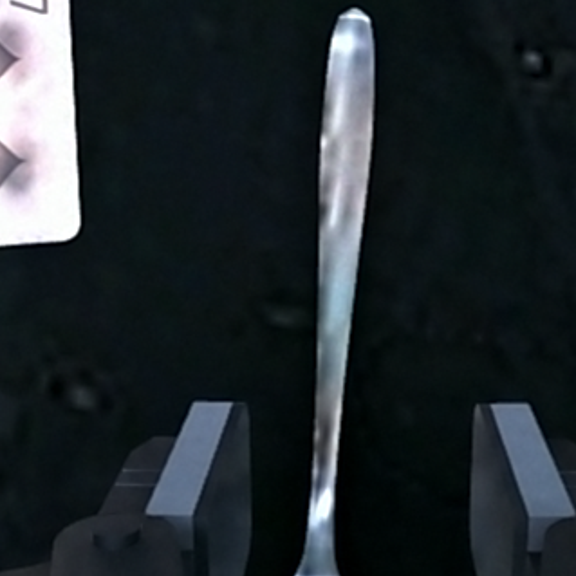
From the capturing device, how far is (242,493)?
154 millimetres

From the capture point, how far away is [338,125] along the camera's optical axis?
24.3 centimetres

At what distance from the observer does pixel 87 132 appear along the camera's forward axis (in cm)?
25.0

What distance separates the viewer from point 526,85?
24.8cm

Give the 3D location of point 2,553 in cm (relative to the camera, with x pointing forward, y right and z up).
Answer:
(23.2, -5.5, -5.2)

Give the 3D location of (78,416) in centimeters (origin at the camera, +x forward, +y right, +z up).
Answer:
(23.7, -4.1, -2.6)

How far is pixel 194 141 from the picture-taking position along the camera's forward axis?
248 millimetres

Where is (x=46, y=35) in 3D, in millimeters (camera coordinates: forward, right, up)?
(253, -50, 52)

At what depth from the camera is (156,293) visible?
24.2 centimetres

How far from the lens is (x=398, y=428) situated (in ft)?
0.77

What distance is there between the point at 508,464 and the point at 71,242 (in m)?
0.13

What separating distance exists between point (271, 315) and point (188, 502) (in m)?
0.12

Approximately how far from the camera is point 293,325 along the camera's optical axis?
0.24 m

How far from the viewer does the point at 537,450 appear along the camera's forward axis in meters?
0.14
